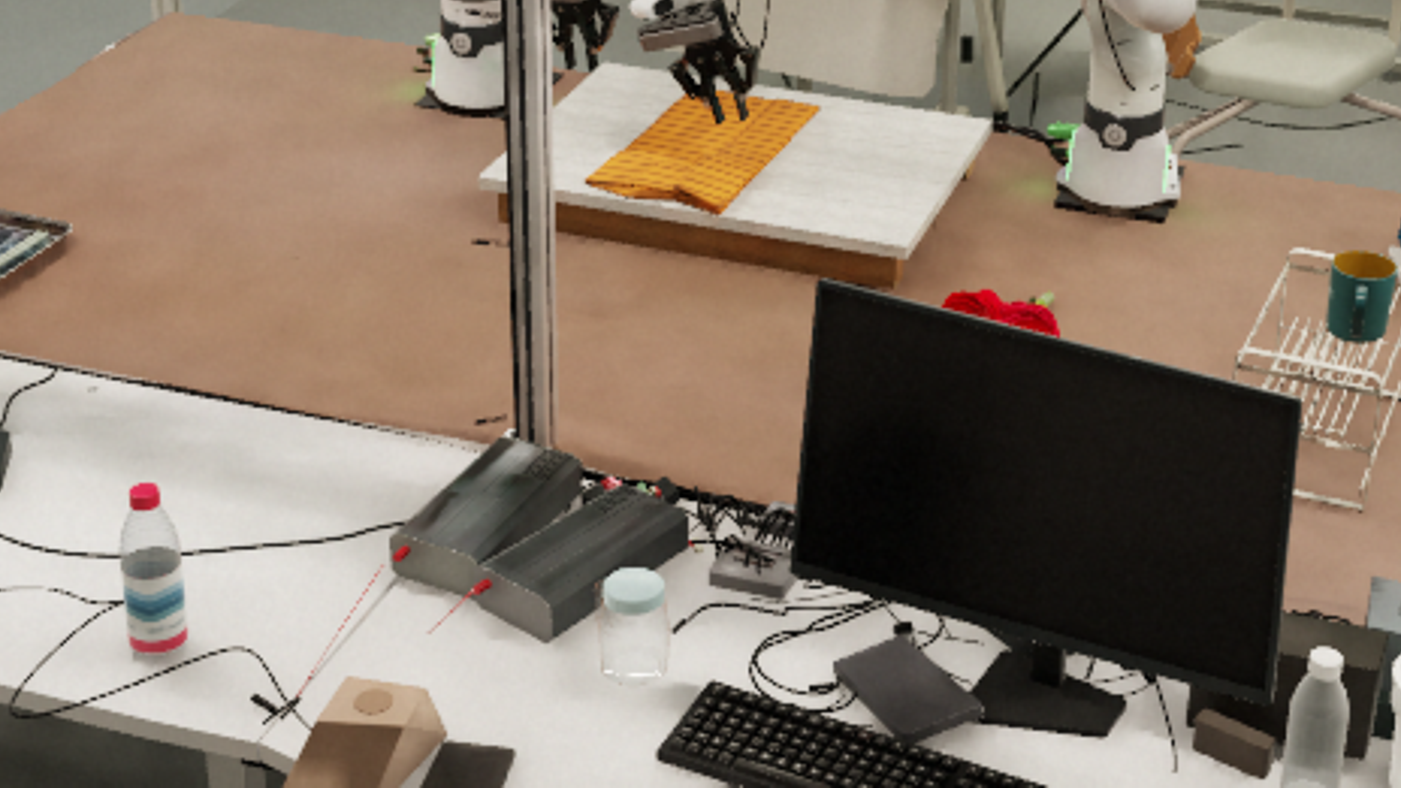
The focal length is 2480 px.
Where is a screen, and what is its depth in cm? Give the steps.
Location: (1034, 496)
Edge pixels: (797, 475), (1282, 596)
Span in the image = √((1282 − 797)² + (596 − 475)²) = 500 px
True span ≈ 50.9 cm
Distance from the camera = focal length × true span ÷ span in the image = 2480 × 50.9 ÷ 500 = 252.5 cm
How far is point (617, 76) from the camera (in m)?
3.927
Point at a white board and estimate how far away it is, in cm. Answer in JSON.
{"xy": [877, 206], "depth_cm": 352.4}
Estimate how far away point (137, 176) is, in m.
3.722
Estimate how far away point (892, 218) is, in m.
3.490
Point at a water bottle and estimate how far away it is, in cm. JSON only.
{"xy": [152, 620], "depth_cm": 261.6}
